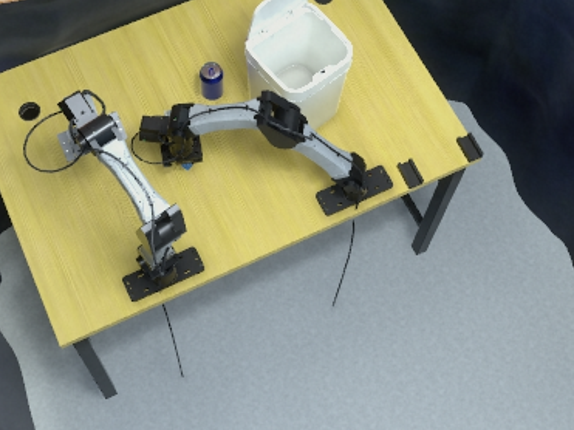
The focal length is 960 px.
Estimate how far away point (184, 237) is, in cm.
244.2
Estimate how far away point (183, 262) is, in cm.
239.8
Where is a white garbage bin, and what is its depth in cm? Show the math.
Location: (321, 62)
Edges: (248, 29), (352, 60)
Size in the image = √((352 - 248)² + (60 - 29)²) = 109 px
Physical size ≈ 26.6 cm
Distance = focal length × physical size / size in the image = 960 × 26.6 / 109 = 234.3 cm
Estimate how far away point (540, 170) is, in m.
3.086
